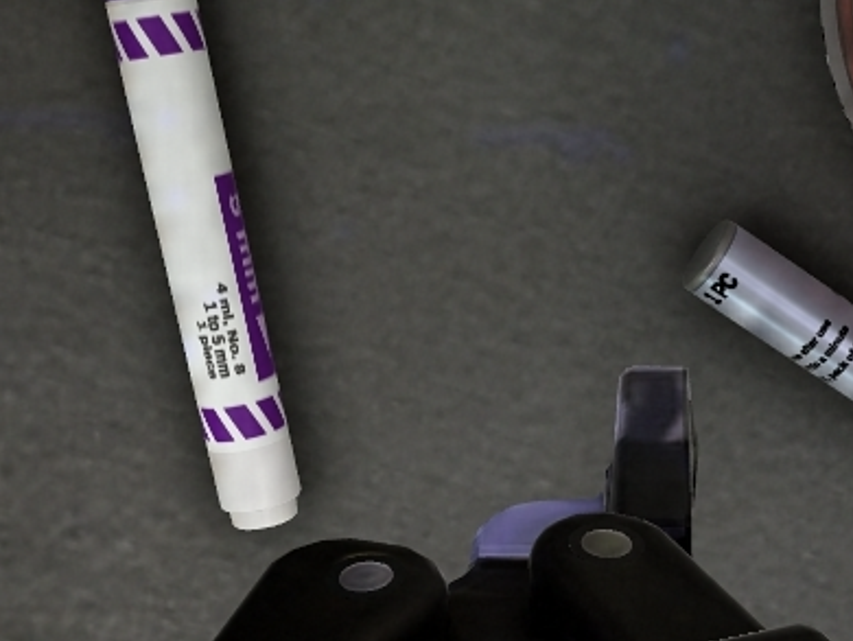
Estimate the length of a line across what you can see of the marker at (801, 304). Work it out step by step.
Actual span ≈ 1.4 cm
Opposite edges: (773, 347), (818, 280)
Span in the image = √((818 − 773)² + (347 − 280)²) = 81 px
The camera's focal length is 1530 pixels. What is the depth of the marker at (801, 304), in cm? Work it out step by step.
Depth = focal length × actual span / span in the image = 1530 × 1.4 / 81 = 26.4 cm
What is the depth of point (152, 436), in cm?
28.1
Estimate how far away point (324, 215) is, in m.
0.274
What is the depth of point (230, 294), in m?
0.261
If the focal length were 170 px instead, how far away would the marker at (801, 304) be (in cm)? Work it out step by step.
Depth = focal length × actual span / span in the image = 170 × 1.4 / 81 = 2.9 cm
